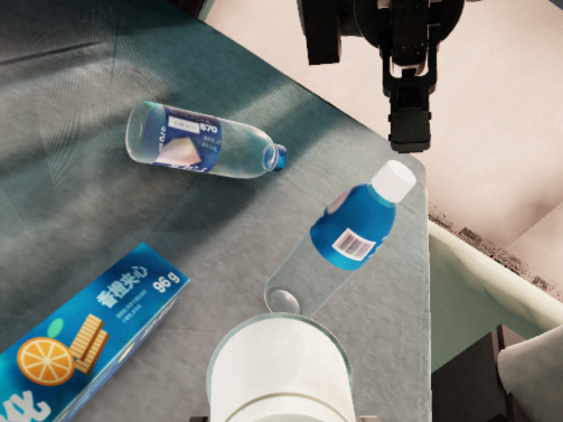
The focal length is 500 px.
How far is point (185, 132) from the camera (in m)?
0.550
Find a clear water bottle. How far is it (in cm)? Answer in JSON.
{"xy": [218, 138], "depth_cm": 57.3}
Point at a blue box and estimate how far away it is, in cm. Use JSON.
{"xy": [6, 394], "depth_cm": 29.9}
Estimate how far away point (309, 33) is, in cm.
39.3
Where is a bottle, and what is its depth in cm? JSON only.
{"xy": [338, 227], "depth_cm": 43.3}
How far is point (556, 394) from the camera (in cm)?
57.2
